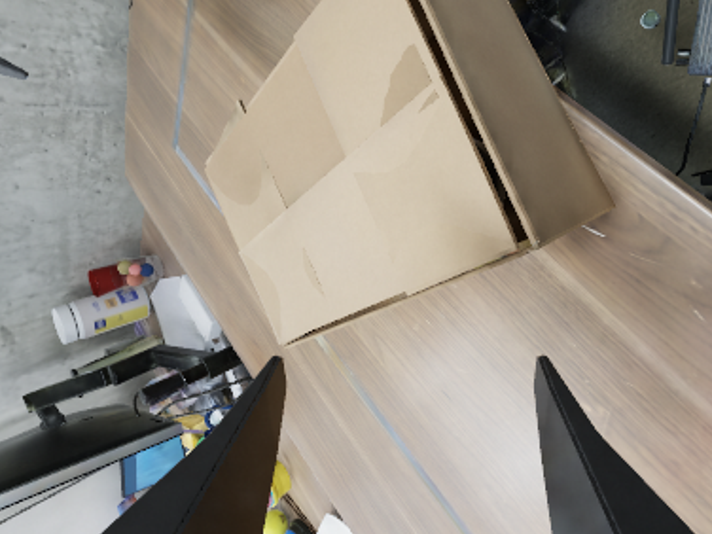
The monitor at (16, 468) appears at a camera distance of 99.7 cm.
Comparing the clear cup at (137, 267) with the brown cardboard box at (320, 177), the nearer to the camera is the brown cardboard box.
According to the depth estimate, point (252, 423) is 11.5 cm from the camera.
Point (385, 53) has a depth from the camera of 24.8 cm.
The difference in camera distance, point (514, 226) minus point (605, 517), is 27.7 cm.
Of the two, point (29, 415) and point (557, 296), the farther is point (29, 415).
